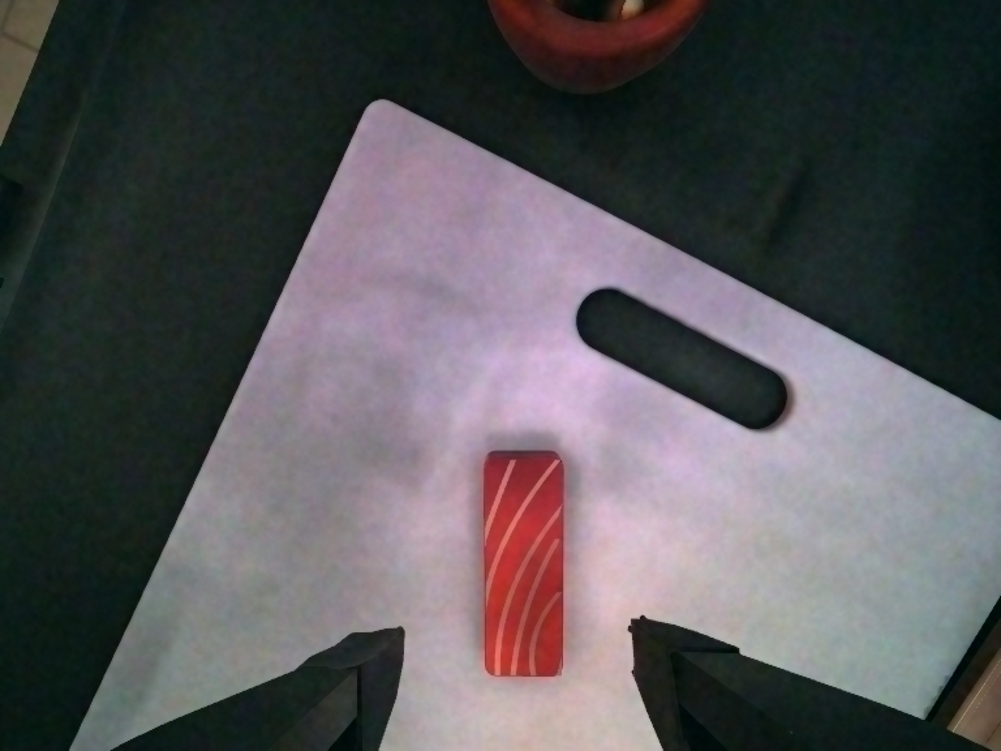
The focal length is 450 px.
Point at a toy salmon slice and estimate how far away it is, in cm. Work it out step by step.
Location: (531, 531)
Edge pixels: (523, 450), (523, 676)
Size in pixels = 676 - 450 = 226 px
Real size ≈ 7.7 cm
Depth = focal length × real size / size in pixels = 450 × 7.7 / 226 = 15.3 cm
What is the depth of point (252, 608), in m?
0.165
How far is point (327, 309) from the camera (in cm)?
15.7
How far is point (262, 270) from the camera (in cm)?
16.4
